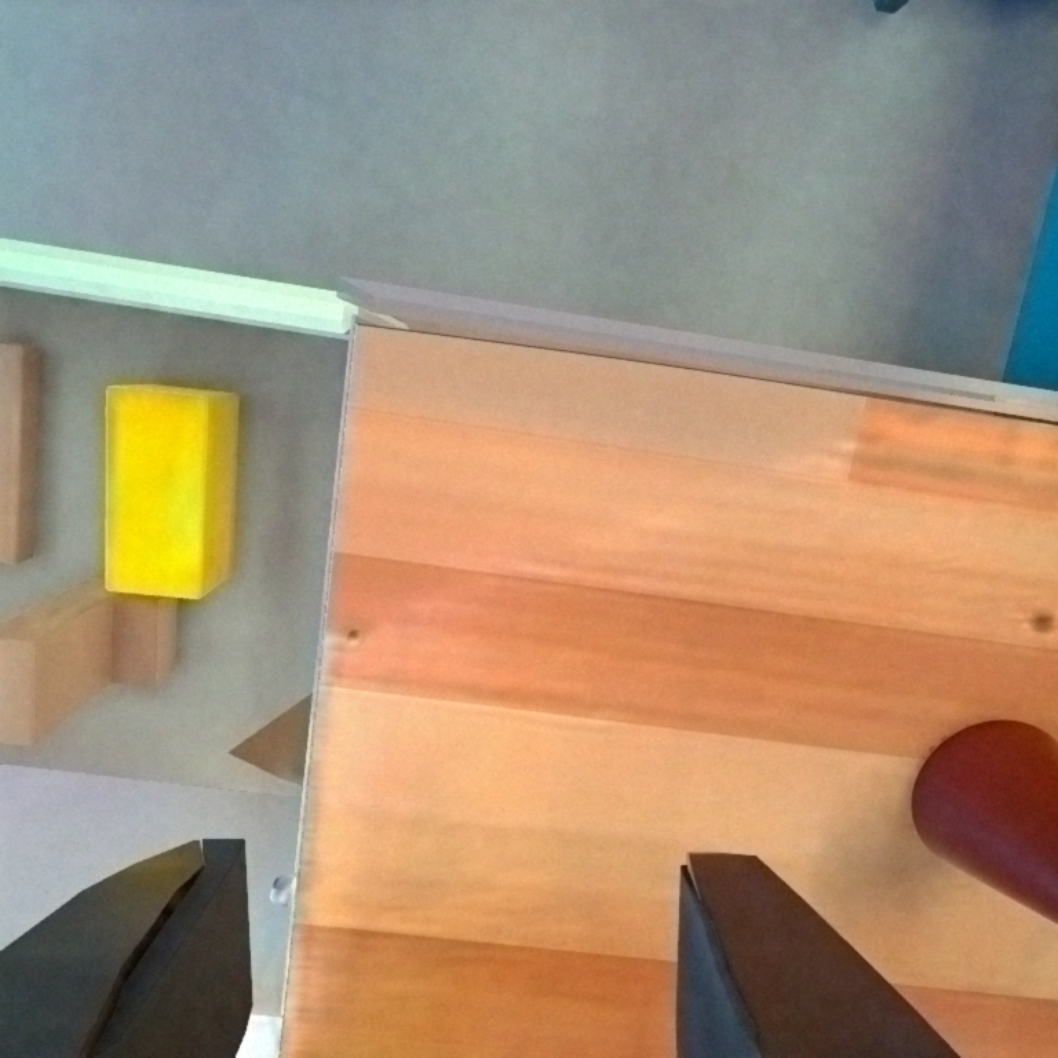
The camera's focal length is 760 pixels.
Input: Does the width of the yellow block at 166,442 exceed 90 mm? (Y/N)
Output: N
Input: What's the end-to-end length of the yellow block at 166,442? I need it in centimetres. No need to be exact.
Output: 6 cm
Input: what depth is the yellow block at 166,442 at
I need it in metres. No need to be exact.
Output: 0.22 m
